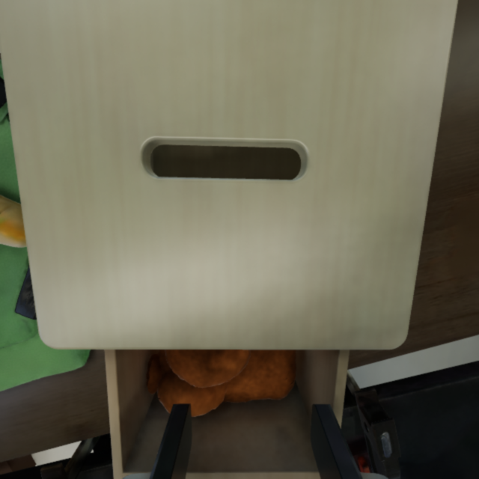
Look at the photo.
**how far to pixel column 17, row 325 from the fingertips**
0.210 meters from the fingertips.

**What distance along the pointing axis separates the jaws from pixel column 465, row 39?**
Roughly 0.102 meters.

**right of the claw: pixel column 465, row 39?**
yes

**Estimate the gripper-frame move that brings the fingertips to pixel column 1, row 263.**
Move the gripper 0.194 meters to the left, 0.050 meters up and 0.089 meters forward.

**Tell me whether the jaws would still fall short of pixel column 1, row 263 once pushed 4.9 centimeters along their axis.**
yes

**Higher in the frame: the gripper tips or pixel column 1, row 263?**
In the frame, pixel column 1, row 263 appears higher than the gripper tips.

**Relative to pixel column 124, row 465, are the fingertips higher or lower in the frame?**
In the frame, the fingertips appear higher than pixel column 124, row 465.

